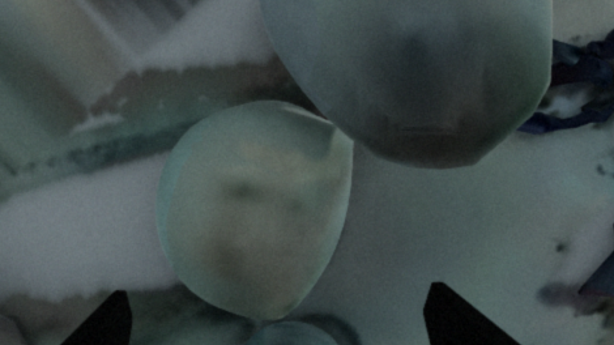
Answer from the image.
deeper object, the spot at pixel <412, 17> vs the spot at pixel <259, 251>: the spot at pixel <259, 251>
the spot at pixel <280, 281> depth value: 6.6 inches
sensor-to-spot at pixel <94, 328> distance: 3.8 inches
range to the spot at pixel <298, 282>: 6.8 inches
the spot at pixel <268, 135> depth: 7.2 inches
depth to the spot at pixel <199, 178>: 6.7 inches
the spot at pixel <259, 251>–the spot at pixel <268, 135> distance: 2.0 inches
